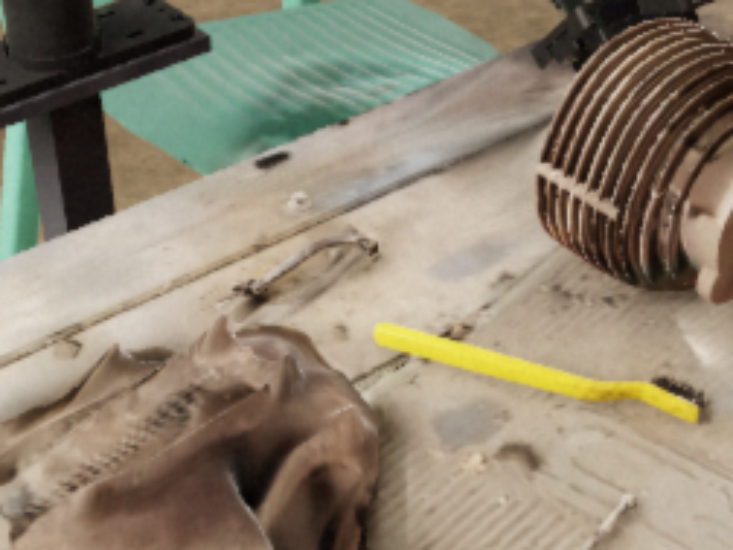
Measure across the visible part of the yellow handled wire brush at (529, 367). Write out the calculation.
Real span ~ 17.1 cm
Edge pixels: (375, 336), (706, 403)
Span in the image = sqrt((706 - 375)**2 + (403 - 336)**2) = 338 px
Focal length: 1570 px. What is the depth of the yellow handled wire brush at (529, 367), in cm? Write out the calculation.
Depth = focal length * real span / span in the image = 1570 * 17.1 / 338 = 79.4 cm
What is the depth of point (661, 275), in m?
0.830
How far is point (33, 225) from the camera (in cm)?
171.7
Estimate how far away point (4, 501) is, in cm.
72.5
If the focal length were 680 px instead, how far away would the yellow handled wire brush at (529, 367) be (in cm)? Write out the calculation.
Depth = focal length * real span / span in the image = 680 * 17.1 / 338 = 34.4 cm
